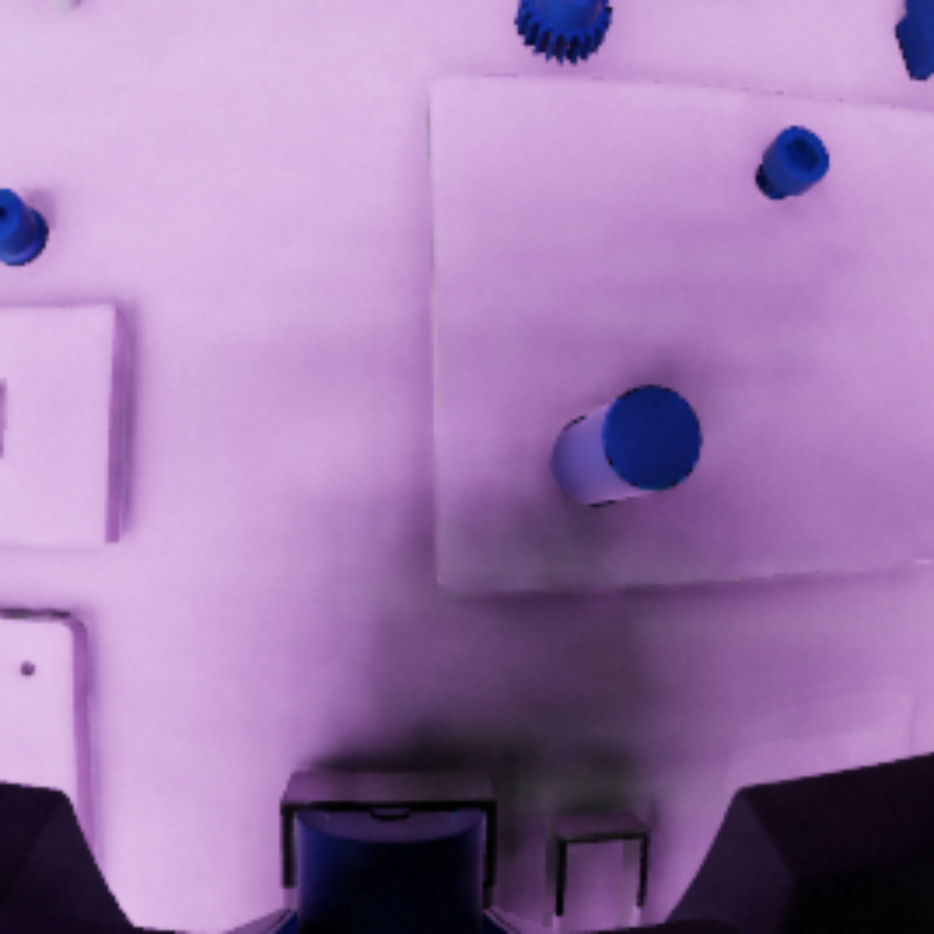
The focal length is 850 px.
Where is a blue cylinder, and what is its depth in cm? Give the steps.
Location: (652, 432)
Endpoints: (605, 406), (648, 492)
Size in the image = sqrt((648 - 605)**2 + (492 - 406)**2) = 96 px
True size ~ 1.4 cm
Distance = focal length * true size / size in the image = 850 * 1.4 / 96 = 12.4 cm
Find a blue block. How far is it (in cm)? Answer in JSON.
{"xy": [932, 33], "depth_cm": 16.5}
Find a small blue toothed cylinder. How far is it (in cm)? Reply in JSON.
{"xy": [582, 15], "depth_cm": 16.9}
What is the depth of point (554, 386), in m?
0.157
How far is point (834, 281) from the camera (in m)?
0.159
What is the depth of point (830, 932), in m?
0.036
